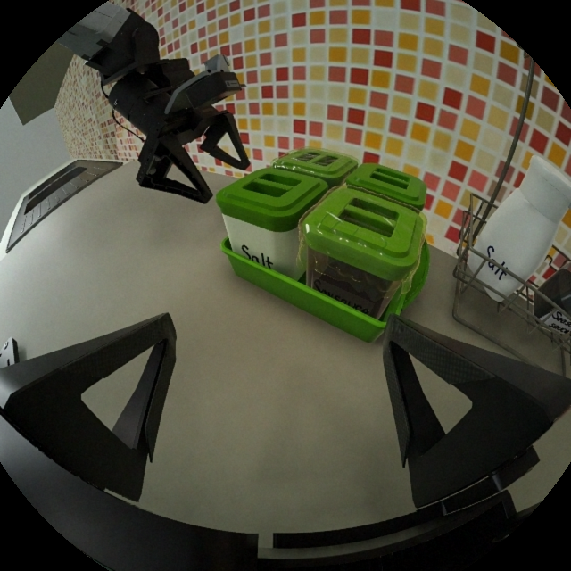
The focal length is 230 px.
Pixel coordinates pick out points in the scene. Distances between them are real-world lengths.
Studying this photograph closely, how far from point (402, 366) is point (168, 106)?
0.939 ft

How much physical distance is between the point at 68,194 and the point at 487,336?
3.258ft

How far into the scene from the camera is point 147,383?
0.076m

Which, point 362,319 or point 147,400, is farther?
point 362,319

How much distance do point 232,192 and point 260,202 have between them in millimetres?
29

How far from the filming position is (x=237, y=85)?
16.2 centimetres

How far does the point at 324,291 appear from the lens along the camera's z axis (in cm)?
15.9

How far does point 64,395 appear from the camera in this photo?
34mm

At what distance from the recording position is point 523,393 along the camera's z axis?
0.081ft

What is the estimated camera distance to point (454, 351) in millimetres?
50

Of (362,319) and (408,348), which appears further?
(362,319)

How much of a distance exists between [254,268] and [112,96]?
0.917 feet

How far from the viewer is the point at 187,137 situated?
0.224 metres

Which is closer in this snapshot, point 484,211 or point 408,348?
point 408,348

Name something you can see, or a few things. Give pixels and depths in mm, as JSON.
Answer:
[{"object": "grey wire rack", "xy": [470, 326], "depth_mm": 169}, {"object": "soy sauce container", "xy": [364, 274], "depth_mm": 124}, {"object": "white salt bottle", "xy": [517, 244], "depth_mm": 107}, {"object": "grey rectangular fixture", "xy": [80, 177], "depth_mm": 555}]

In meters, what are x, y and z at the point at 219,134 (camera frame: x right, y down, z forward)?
(-0.087, -0.202, 0.254)

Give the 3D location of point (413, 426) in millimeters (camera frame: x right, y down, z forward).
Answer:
(47, 51, 64)

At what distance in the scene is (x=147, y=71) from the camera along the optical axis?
0.176 meters
